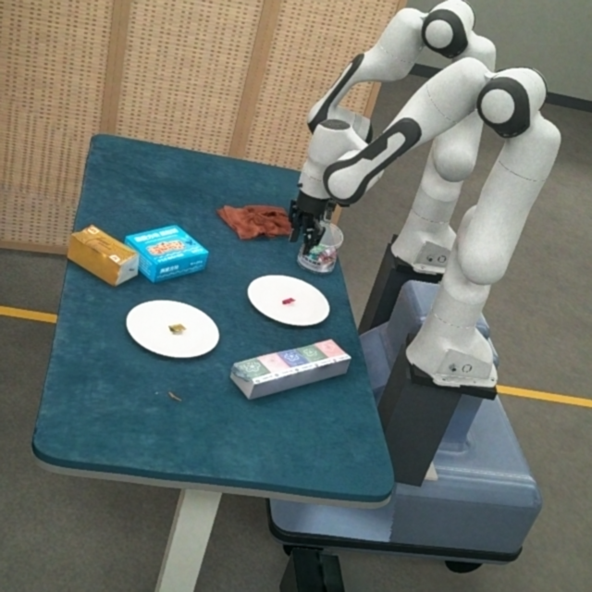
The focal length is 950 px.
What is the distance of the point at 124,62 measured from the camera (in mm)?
3142

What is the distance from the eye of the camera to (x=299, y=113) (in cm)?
337.1

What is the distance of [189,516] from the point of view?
80.72 inches

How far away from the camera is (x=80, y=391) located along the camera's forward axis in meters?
1.88

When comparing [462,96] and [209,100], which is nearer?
[462,96]

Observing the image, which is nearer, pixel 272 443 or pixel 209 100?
pixel 272 443

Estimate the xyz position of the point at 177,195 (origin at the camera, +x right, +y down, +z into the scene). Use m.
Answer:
(-0.334, -0.282, 2.655)

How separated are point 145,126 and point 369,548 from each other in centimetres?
164.5

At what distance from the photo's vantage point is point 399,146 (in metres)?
2.01

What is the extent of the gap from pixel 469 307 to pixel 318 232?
399 mm

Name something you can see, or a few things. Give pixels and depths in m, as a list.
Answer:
- blue cookie box (160,257): 2.267 m
- brown cloth (260,220): 2.618 m
- gold tissue pack (117,258): 2.189 m

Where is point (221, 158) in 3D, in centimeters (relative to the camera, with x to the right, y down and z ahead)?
(-23.0, -42.5, 292.5)

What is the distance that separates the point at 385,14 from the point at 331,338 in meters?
1.45

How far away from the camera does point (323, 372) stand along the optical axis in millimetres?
2097

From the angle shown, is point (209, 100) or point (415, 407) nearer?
point (415, 407)

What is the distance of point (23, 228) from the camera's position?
3.44 m

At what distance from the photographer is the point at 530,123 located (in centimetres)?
189.8

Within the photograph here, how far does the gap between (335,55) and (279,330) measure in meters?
1.40
